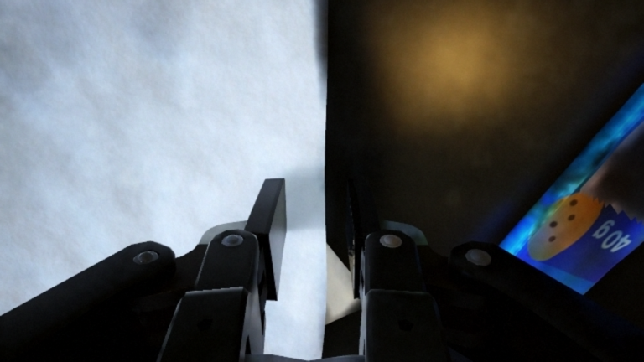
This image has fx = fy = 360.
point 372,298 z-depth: 6.2 cm
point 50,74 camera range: 12.2 cm
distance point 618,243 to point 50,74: 21.2 cm
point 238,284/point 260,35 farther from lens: point 260,35
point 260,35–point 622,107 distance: 13.2 cm
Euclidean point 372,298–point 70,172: 12.6 cm
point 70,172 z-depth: 13.4 cm
